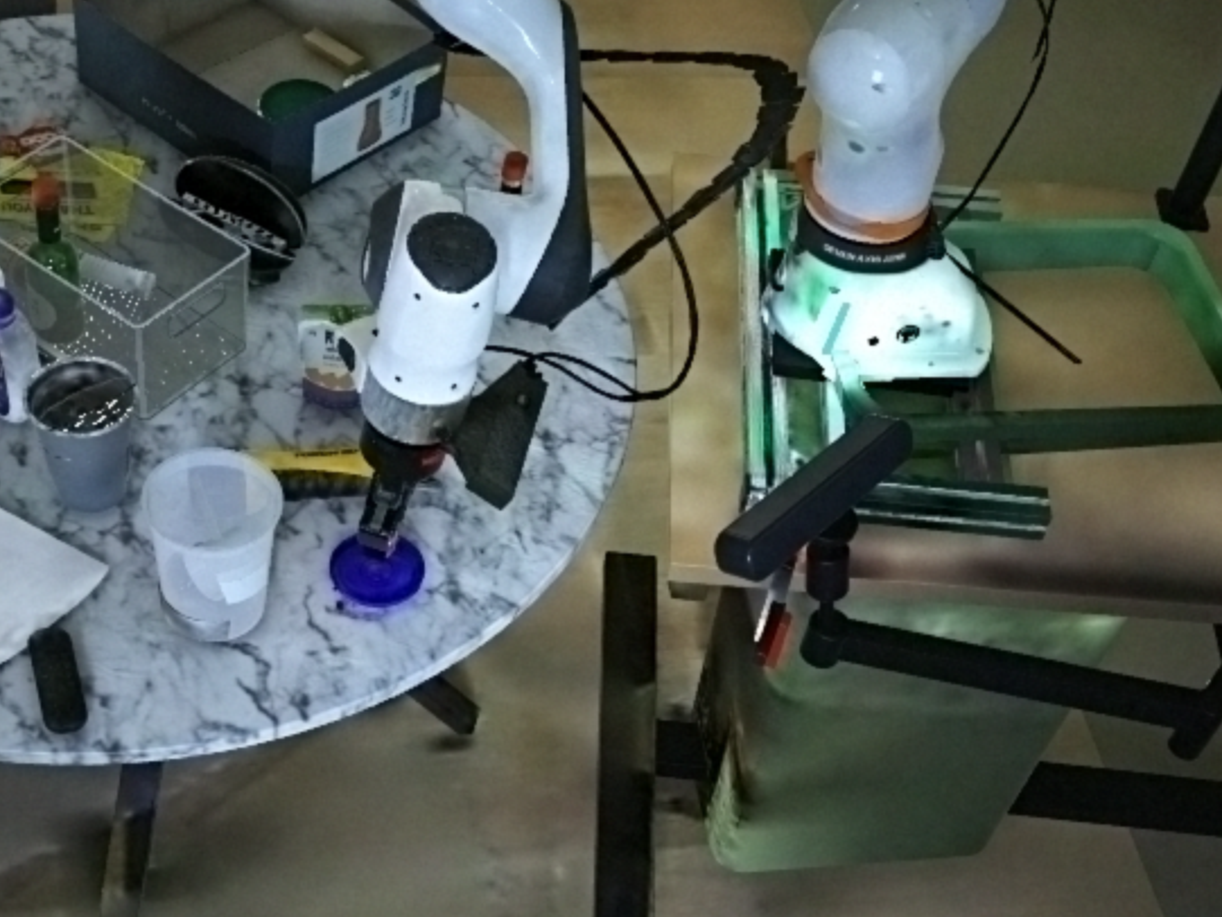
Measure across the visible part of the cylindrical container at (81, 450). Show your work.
Physical span ~ 14.2 cm
Edges: (81, 356), (81, 512)
Span in the image = 512 - 356 = 156 px
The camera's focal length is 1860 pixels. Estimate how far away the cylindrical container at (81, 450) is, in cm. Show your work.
Distance from the camera = focal length * physical span / span in the image = 1860 * 14.2 / 156 = 169.3 cm
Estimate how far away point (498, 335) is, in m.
1.91
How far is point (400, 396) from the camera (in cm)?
145.3
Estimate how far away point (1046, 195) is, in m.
2.04
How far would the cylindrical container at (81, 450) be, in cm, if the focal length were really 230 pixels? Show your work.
Distance from the camera = focal length * physical span / span in the image = 230 * 14.2 / 156 = 20.9 cm
